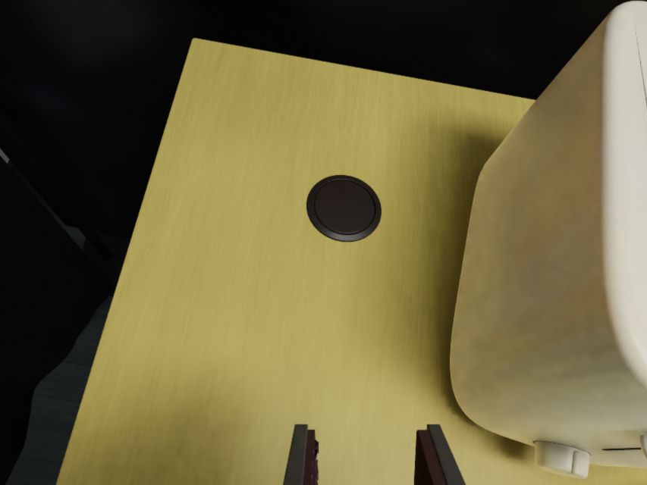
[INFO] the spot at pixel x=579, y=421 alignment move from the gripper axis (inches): right: 3.9 / down: 1.5
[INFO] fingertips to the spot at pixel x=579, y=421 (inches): 5.0
